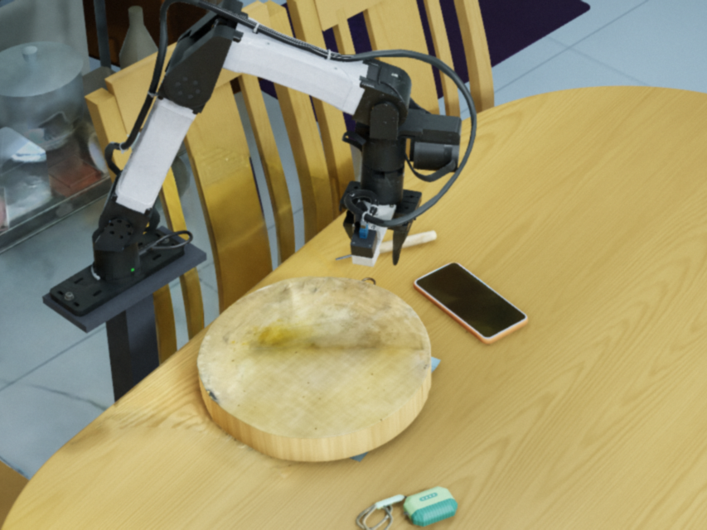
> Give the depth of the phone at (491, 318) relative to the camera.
9 feet
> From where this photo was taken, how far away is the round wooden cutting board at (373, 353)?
8 feet
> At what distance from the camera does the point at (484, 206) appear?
9 feet
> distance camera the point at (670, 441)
8 feet
